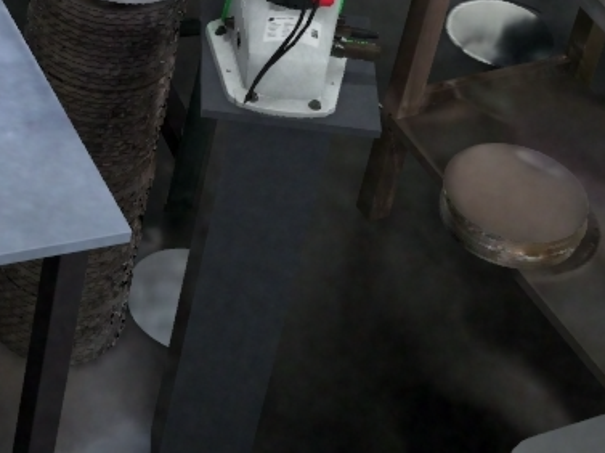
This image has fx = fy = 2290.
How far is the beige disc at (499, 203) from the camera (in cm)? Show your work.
Real span ≈ 22.8 cm
Endpoints: (441, 194), (587, 218)
Span in pixels = √((587 - 441)² + (218 - 194)²) = 148 px
Depth = focal length · real span / span in pixels = 2290 · 22.8 / 148 = 352.8 cm
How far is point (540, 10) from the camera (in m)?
4.490
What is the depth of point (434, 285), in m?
3.818
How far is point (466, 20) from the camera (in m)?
4.422
